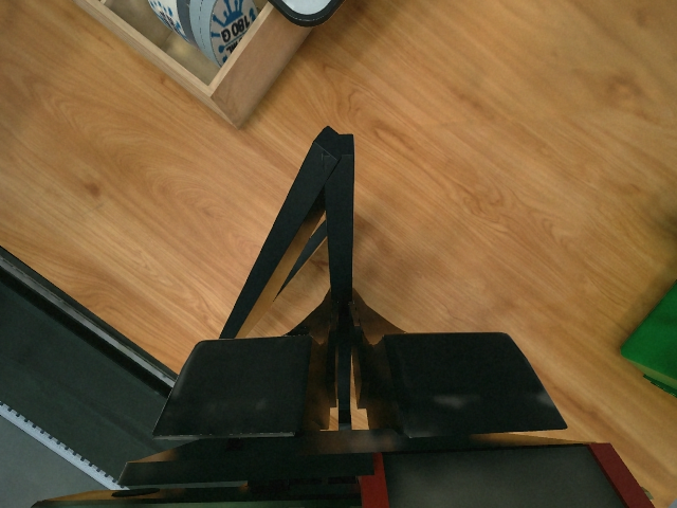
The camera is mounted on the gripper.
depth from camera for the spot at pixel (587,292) Approximately 22.7 cm.
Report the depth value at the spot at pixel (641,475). Approximately 23.9 cm.
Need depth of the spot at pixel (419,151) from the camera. Approximately 22.0 cm.
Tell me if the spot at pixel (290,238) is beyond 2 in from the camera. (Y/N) Y.
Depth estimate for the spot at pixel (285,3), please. Approximately 15.9 cm.
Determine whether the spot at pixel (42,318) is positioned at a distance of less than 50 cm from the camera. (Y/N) Y.
